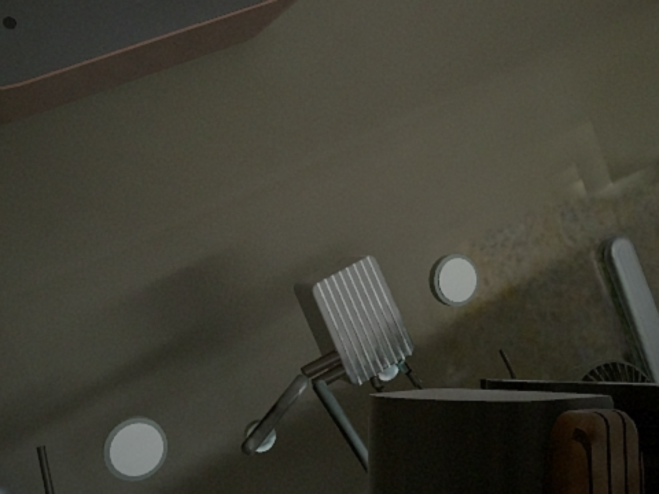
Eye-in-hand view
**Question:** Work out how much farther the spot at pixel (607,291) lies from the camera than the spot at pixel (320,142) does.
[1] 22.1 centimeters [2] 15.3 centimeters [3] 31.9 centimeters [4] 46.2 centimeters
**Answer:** [1]

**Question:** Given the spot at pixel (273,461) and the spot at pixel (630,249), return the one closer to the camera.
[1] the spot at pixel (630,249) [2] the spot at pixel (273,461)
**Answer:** [2]

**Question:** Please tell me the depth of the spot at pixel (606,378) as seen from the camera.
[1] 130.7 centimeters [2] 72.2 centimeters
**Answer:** [1]

